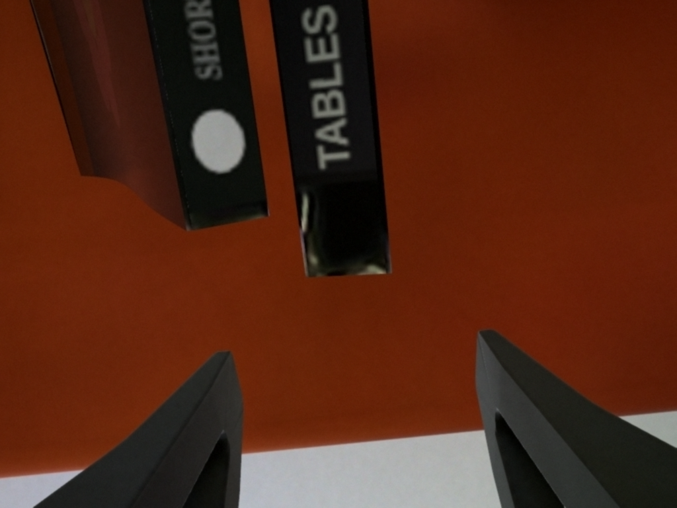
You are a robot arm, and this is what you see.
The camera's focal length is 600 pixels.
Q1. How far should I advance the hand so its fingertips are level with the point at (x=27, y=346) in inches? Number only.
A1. 6.5

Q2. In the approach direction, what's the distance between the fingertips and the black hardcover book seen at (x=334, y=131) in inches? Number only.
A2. 1.1

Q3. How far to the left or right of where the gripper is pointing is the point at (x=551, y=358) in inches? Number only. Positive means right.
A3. 4.6

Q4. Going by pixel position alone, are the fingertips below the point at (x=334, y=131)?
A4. Yep.

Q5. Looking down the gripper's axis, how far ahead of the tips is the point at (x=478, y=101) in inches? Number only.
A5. 7.9

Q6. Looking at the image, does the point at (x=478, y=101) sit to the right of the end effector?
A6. Yep.

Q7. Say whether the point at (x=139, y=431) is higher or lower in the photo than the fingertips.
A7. Lower.

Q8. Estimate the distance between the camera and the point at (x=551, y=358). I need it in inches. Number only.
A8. 13.1

